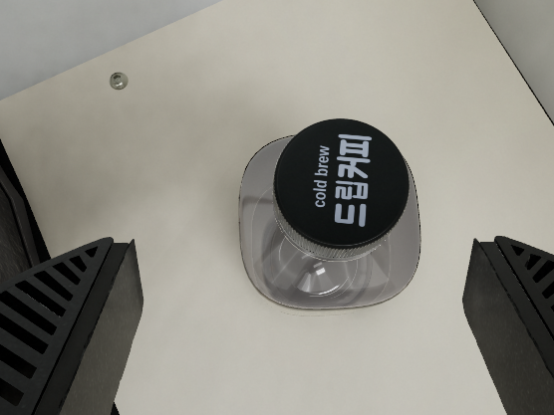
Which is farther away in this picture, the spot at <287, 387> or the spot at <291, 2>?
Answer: the spot at <291, 2>
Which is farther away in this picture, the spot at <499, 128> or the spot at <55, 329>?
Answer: the spot at <499, 128>
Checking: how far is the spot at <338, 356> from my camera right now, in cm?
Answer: 30.2cm
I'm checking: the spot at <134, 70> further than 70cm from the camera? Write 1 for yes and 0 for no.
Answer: 0
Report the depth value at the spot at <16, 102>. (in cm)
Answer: 34.1cm
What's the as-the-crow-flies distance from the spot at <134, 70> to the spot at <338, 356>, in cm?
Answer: 21.3cm
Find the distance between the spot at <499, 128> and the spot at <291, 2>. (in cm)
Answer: 15.3cm
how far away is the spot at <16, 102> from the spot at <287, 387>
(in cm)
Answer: 23.7cm
